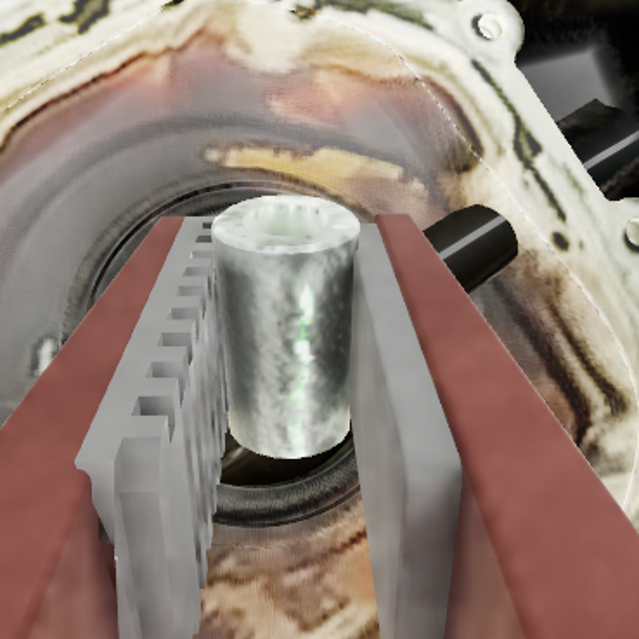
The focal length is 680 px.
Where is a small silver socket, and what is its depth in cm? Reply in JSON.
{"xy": [284, 267], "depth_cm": 6.0}
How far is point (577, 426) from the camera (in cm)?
14.6
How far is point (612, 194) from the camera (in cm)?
15.9
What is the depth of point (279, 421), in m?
0.069
